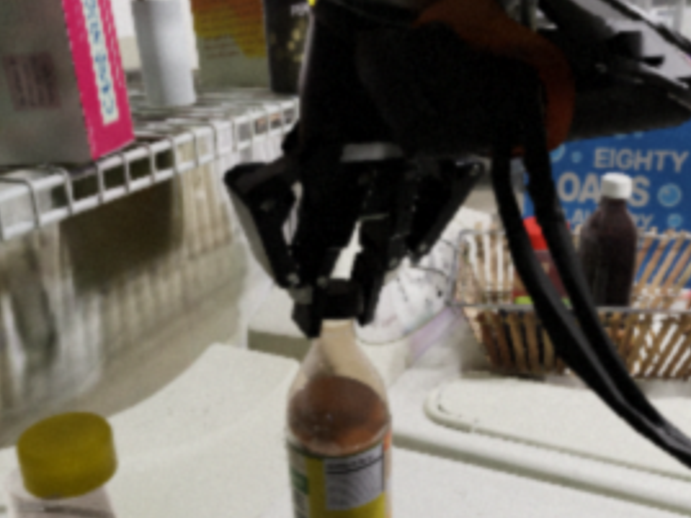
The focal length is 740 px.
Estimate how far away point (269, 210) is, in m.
0.318
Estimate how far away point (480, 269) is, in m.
0.985
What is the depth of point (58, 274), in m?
0.861
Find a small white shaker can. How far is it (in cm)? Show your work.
Position in the image: (155, 19)
Edge pixels: (139, 51), (187, 44)
Span in pixels = sqrt((187 - 139)^2 + (51 - 44)^2) = 49 px
Physical span ≈ 4.0 cm
Distance = focal length * physical span / span in pixels = 740 * 4.0 / 49 = 60.4 cm
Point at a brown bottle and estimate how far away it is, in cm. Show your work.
Position in the image: (351, 429)
Edge pixels: (286, 456), (391, 456)
Span in pixels = 391 - 286 = 105 px
Physical span ≈ 6.0 cm
Distance = focal length * physical span / span in pixels = 740 * 6.0 / 105 = 42.3 cm
